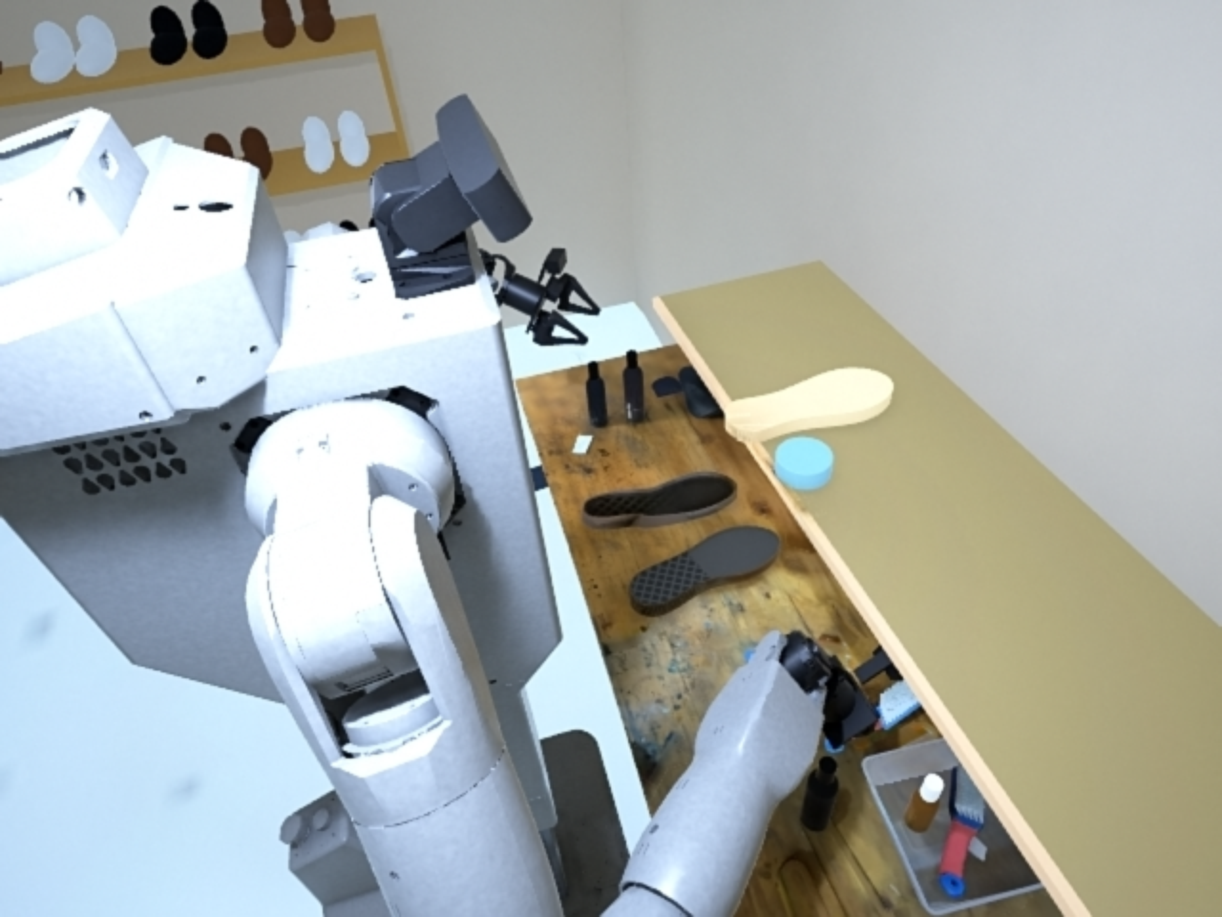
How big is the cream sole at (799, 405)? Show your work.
Actual span ≈ 25.9 cm
Endpoints: (725, 420), (893, 386)
Apparent span = √((893 - 725)² + (420 - 386)²) = 171 px
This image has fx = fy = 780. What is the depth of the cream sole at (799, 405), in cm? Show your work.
Distance = focal length × actual span / apparent span = 780 × 25.9 / 171 = 118.1 cm
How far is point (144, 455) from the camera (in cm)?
56.1
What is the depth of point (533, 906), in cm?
53.8
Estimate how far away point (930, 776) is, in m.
0.910
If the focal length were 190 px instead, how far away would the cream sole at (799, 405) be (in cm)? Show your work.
Distance = focal length × actual span / apparent span = 190 × 25.9 / 171 = 28.8 cm
